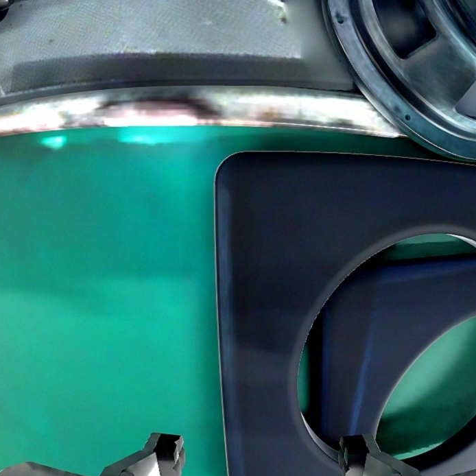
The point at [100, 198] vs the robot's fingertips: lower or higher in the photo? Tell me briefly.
The point at [100, 198] is higher in the photo.
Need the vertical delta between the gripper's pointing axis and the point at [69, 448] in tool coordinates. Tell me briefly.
8.2 cm down in the wrist view.
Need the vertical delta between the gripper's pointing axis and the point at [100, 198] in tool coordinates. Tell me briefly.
12.1 cm up in the wrist view.
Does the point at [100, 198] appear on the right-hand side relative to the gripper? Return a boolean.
false
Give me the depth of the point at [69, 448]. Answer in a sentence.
It's roughly 23.3 cm from the lens.
